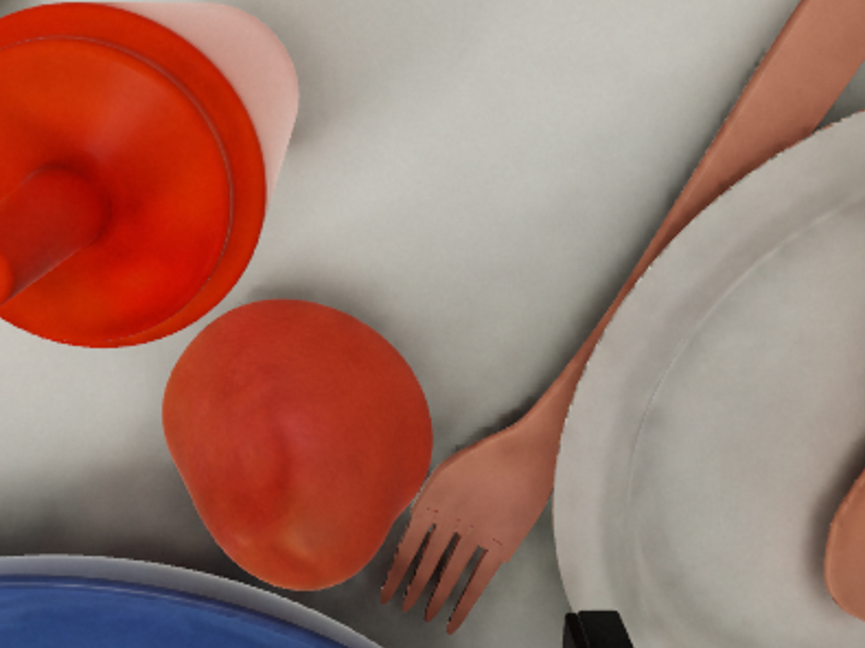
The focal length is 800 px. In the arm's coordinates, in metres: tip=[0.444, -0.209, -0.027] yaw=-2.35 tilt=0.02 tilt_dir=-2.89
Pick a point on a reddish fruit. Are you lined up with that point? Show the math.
Reddish fruit: pixel (298, 476)
Spot straight below the gripper: (282, 549)
Error right in the picture ~ 0.003 m
Error up in the picture ~ 0.013 m
Picture right, in the arm's axes = (cos(yaw), sin(yaw)) = (cos(-2.35), sin(-2.35)) = (-0.703, -0.711)
Picture up, in the arm's axes = (-sin(yaw), cos(yaw)) = (0.711, -0.703)
Move = error right * picture right + error up * picture up = 0.003 * (-0.703, -0.711) + 0.013 * (0.711, -0.703) = (0.007, -0.011) m
Goal = tip + move = (0.444, -0.209) + (0.007, -0.011) = (0.451, -0.220) m
Length of the move = sqrt(0.007**2 + (-0.011)**2) = 0.013 m
Lined up (within 0.02 m)? 0.013 < 0.02, so yes
